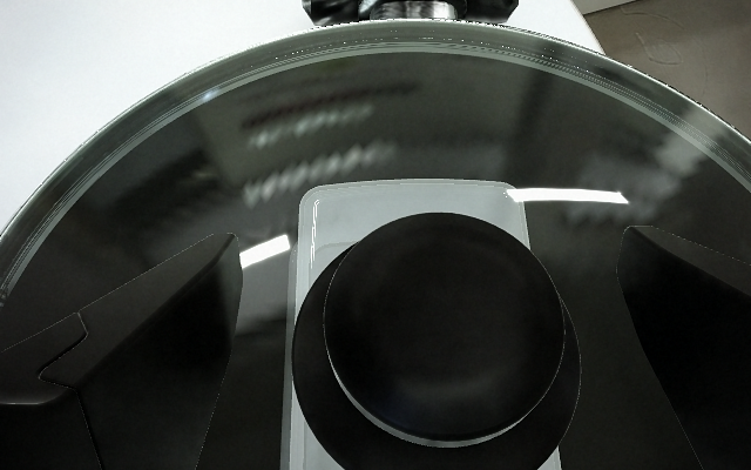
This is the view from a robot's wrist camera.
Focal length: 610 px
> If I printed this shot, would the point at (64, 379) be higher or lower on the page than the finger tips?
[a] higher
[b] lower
b
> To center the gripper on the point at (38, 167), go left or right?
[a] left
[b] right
a
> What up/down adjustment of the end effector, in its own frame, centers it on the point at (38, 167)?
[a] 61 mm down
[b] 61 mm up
a
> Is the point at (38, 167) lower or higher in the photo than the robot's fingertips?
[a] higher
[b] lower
a
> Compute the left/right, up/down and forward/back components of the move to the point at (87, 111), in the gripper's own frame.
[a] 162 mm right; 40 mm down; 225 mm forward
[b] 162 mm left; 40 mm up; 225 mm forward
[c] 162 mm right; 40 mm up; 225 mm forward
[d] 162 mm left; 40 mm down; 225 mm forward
d
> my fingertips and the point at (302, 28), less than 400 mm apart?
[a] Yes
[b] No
a
